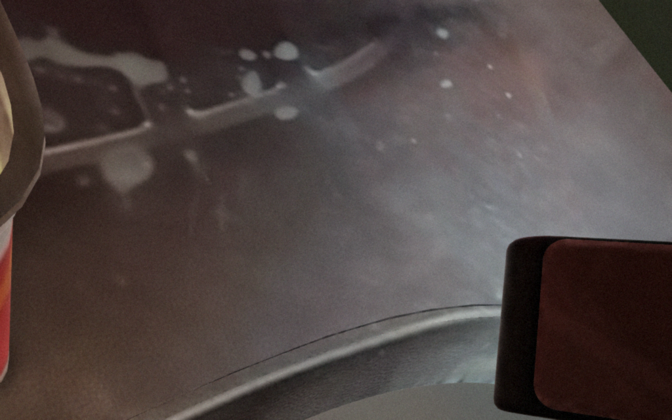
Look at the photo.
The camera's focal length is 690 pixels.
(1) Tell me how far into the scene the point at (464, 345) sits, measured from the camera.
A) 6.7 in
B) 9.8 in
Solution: B
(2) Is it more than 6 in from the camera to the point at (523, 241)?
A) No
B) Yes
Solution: A
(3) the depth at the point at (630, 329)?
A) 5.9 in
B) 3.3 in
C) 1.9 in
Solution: B
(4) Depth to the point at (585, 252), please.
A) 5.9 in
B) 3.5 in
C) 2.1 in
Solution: B
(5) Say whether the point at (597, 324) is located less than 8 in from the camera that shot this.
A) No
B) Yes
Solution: B
